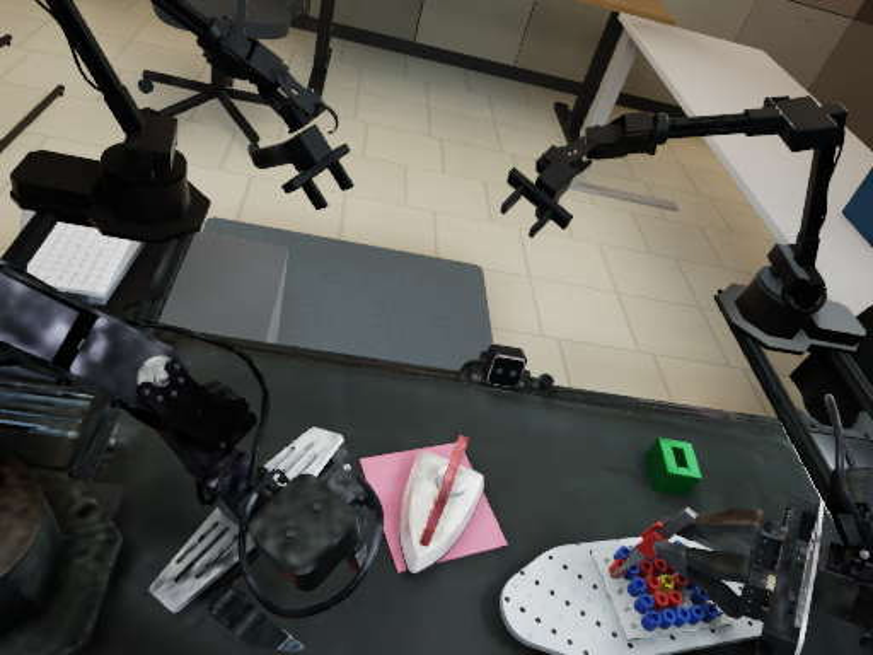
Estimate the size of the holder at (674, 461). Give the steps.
Actual size ≈ 6.5 cm
Edge pixels: (666, 438), (679, 494)
Size in the image = √((679 - 666)² + (494 - 438)²) = 57 px
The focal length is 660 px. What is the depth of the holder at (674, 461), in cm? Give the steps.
Distance = focal length × actual size / size in the image = 660 × 6.5 / 57 = 75.3 cm
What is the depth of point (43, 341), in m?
0.34
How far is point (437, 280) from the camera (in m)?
2.22
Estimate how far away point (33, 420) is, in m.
0.64
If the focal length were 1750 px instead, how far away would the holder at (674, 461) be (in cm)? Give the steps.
Distance = focal length × actual size / size in the image = 1750 × 6.5 / 57 = 199.6 cm
